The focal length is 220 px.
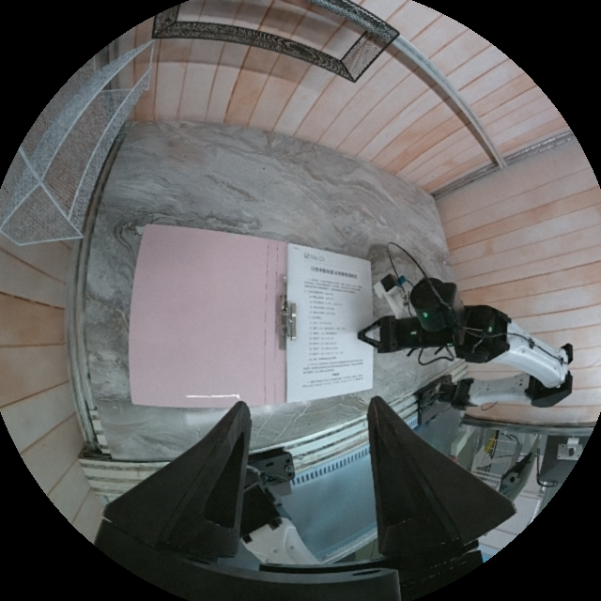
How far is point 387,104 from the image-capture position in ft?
1.279

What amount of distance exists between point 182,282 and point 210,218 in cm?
12.8

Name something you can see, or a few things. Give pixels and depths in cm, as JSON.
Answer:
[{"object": "printed paper sheet", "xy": [320, 342], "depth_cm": 41.4}, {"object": "pink folder", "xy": [185, 346], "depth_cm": 31.1}]

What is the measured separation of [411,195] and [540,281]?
597 mm

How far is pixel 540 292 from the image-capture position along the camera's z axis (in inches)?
17.81

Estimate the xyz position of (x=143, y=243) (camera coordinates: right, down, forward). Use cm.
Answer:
(-26.4, -9.5, 29.7)

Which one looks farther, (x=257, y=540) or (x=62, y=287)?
(x=62, y=287)

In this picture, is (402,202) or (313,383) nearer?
(313,383)

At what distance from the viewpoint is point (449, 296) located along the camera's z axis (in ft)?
0.816

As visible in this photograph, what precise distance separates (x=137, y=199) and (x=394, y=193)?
2.341 feet

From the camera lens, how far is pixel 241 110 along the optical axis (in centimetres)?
39.1

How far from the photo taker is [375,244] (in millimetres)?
535

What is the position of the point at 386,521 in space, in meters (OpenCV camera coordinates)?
(0.035, 0.091, 0.053)

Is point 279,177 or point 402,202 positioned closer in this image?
point 279,177

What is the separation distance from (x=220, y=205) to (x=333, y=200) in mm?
271

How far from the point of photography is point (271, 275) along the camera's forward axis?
0.394 metres

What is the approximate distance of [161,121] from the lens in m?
0.320

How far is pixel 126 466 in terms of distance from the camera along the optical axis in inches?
8.69
